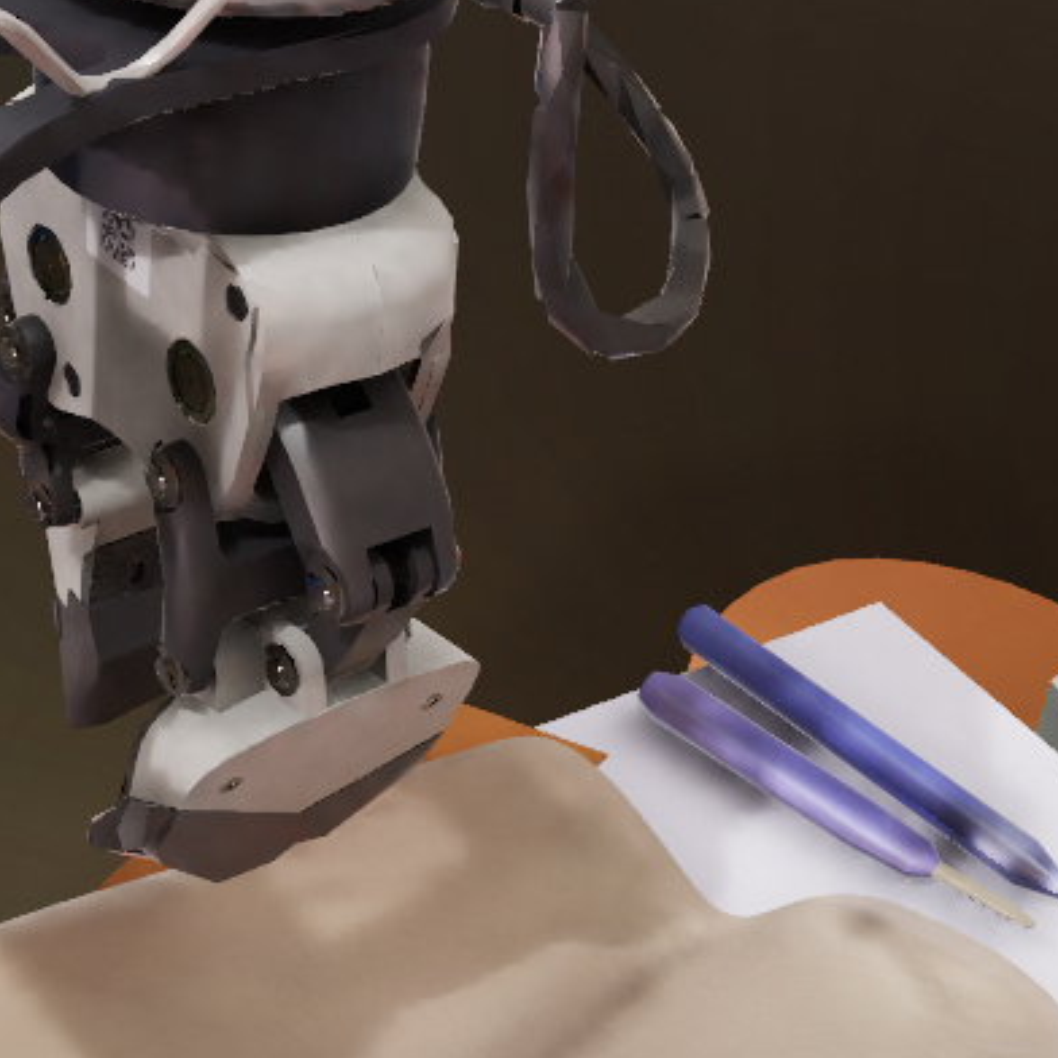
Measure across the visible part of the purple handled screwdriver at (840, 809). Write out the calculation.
Actual span ≈ 9.0 cm
Endpoints: (645, 682), (1013, 922)
Span in pixels = √((1013 - 645)² + (922 - 682)²) = 439 px
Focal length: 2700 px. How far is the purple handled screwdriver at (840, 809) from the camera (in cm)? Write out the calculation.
Depth = focal length × actual span / span in pixels = 2700 × 9.0 / 439 = 55.4 cm
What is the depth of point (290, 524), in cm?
39.7
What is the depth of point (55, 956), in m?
0.491
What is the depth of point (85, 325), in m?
0.414
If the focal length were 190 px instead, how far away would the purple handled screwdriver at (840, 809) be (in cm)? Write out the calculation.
Depth = focal length × actual span / span in pixels = 190 × 9.0 / 439 = 3.9 cm
